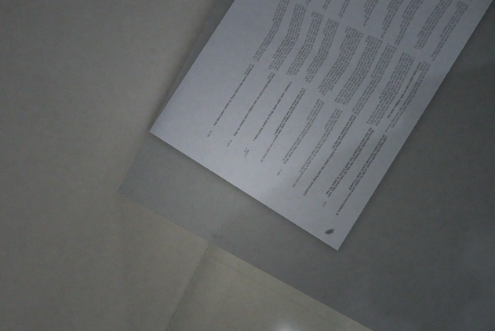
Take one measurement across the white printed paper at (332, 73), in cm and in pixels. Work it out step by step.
Physical size ~ 21.0 cm
Edges: (229, 8), (415, 125)
Apparent size = sqrt((415 - 229)**2 + (125 - 8)**2) = 220 px
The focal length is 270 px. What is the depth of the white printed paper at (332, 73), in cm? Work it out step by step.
Depth = focal length * physical size / apparent size = 270 * 21.0 / 220 = 25.8 cm
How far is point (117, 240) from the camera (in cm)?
32.3
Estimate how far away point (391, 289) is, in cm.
23.0
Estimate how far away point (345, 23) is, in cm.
26.0
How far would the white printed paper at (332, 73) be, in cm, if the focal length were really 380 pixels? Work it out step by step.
Depth = focal length * physical size / apparent size = 380 * 21.0 / 220 = 36.3 cm
